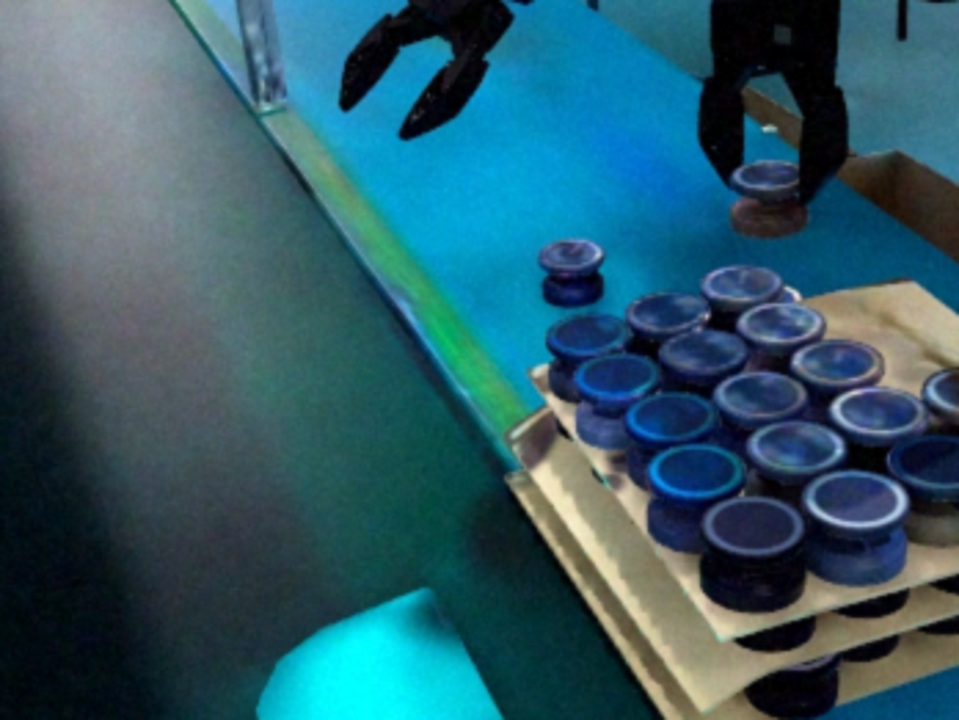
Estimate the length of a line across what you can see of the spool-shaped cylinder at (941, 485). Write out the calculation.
Real size ≈ 7.1 cm
Opposite edges: (941, 436), (941, 548)
Apparent size = 548 − 436 = 112 px
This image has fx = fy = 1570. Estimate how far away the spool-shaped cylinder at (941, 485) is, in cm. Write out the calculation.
Distance from the camera = focal length × real size ÷ apparent size = 1570 × 7.1 ÷ 112 = 99.5 cm
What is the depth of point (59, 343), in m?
1.54
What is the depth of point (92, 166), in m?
1.91
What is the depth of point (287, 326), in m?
1.51
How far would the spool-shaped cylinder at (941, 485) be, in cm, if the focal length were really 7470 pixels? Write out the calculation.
Distance from the camera = focal length × real size ÷ apparent size = 7470 × 7.1 ÷ 112 = 473.5 cm
